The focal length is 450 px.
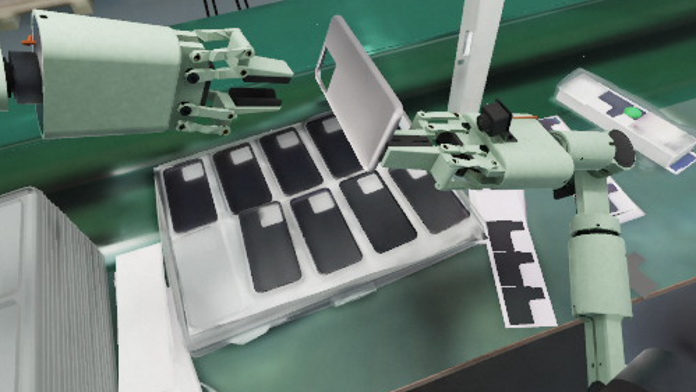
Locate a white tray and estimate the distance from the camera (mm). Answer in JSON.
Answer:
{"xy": [214, 320], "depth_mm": 711}

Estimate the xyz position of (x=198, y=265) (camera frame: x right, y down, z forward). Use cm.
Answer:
(-25.4, 11.8, 77.1)

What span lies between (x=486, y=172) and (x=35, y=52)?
0.378 metres

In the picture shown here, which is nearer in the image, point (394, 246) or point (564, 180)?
point (564, 180)

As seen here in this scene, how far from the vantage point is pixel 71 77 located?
0.324 m

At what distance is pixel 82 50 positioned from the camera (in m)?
0.315

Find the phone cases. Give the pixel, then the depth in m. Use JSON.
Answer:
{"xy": [357, 96], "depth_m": 0.442}

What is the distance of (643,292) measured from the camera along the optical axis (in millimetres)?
740

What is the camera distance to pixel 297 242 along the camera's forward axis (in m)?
0.780

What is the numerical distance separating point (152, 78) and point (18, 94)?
0.291 ft

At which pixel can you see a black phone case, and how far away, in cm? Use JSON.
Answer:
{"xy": [237, 177], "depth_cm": 88.8}

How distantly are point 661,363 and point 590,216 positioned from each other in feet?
1.524

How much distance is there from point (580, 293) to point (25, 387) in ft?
2.102

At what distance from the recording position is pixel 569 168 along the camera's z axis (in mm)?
467

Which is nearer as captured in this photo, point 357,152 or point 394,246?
point 357,152

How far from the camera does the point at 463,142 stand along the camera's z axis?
17.46 inches

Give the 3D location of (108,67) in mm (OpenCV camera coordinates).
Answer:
(-176, -94, 332)

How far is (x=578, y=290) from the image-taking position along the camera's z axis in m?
0.529

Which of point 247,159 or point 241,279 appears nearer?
point 241,279

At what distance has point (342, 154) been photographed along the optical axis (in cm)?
90.9
